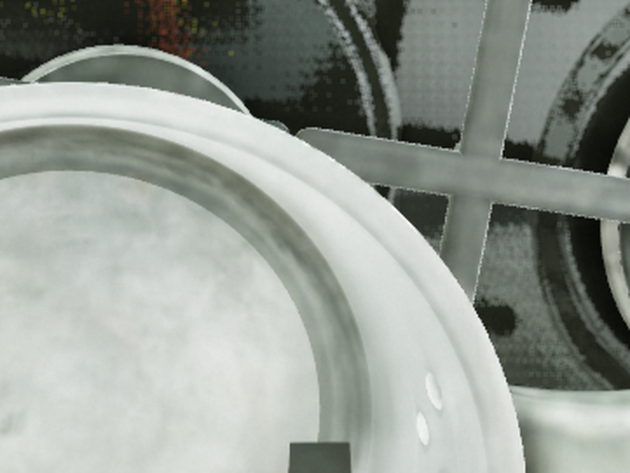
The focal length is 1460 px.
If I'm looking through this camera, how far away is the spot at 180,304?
approx. 31.7 cm
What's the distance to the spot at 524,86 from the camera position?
approx. 39.1 cm
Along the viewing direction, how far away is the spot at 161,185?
approx. 31.2 cm
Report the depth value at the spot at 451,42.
approx. 38.6 cm
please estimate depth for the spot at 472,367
approx. 24.9 cm
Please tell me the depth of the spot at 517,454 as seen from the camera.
approx. 25.2 cm
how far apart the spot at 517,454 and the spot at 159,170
approx. 10.4 cm
